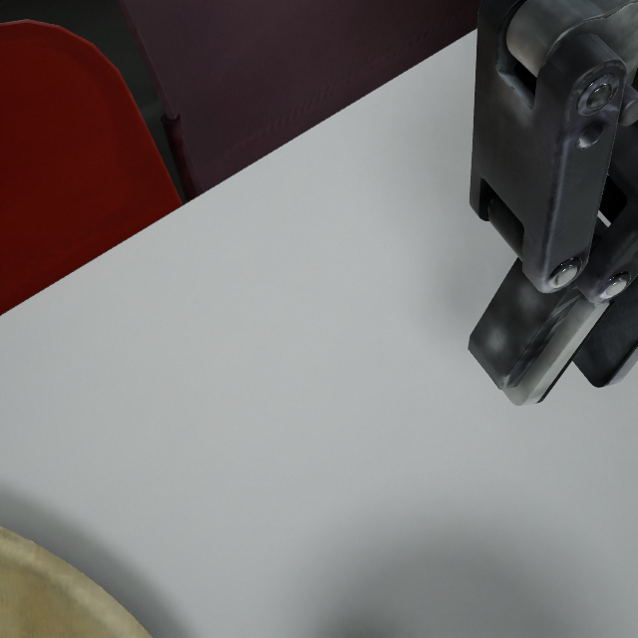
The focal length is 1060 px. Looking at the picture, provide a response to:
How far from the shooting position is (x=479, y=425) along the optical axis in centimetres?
32.7

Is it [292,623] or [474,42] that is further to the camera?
[474,42]

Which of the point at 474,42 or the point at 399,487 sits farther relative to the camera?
the point at 474,42

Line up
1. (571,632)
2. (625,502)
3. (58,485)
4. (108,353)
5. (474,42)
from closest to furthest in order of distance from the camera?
(571,632), (625,502), (58,485), (108,353), (474,42)

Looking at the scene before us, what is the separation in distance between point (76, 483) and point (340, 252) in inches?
4.85

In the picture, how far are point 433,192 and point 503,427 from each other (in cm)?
10.7

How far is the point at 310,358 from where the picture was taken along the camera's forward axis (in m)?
0.35

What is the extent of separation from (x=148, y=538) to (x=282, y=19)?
0.39m

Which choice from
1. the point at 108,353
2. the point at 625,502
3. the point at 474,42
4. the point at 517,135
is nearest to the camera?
the point at 517,135

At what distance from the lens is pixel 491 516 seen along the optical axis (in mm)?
307

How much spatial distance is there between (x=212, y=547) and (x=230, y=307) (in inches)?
3.66

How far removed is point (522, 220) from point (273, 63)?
46.0 cm

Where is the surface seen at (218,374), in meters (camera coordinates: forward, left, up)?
(0.353, 0.034, -0.019)

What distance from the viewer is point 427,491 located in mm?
315

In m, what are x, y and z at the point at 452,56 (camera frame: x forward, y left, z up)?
(0.444, -0.056, 0.111)

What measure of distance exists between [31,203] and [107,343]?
0.524ft

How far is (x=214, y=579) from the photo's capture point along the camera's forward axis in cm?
30.6

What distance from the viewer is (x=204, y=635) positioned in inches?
11.62

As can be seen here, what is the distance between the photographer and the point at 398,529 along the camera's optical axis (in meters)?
0.31

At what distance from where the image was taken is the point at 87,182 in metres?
0.50

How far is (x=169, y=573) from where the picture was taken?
0.31 metres

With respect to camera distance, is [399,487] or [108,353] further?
[108,353]

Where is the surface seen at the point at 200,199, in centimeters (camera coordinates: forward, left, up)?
(40.9, 4.6, 4.6)
